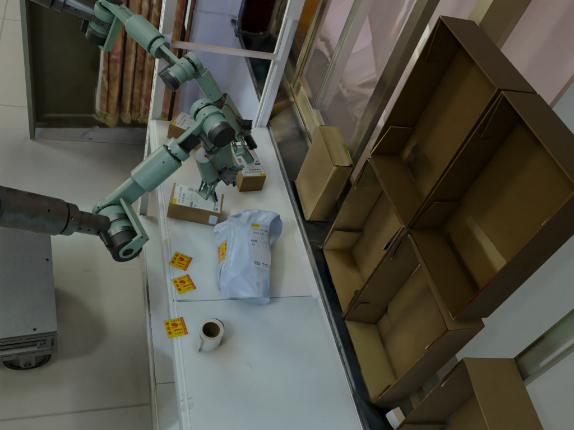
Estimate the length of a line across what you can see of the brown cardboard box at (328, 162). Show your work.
True size ≈ 26.3 cm
Edge pixels: (306, 216), (341, 134)
Apparent size = √((341 - 306)² + (216 - 134)²) = 89 px
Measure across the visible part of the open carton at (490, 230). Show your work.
True size ≈ 39.0 cm
Edge pixels: (443, 300), (564, 123)
Apparent size = √((564 - 443)² + (300 - 123)²) = 214 px
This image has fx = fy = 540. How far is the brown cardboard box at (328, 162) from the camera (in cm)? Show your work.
Distance = focal length · true size / apparent size = 540 · 26.3 / 89 = 159.6 cm
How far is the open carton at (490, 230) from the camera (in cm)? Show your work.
Distance = focal length · true size / apparent size = 540 · 39.0 / 214 = 98.4 cm
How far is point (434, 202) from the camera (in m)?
1.088
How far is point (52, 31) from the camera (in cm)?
231.3
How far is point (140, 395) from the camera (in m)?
1.896
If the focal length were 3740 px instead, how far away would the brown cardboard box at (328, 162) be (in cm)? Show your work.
Distance = focal length · true size / apparent size = 3740 · 26.3 / 89 = 1105.2 cm
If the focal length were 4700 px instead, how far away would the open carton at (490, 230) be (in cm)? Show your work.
Distance = focal length · true size / apparent size = 4700 · 39.0 / 214 = 856.5 cm
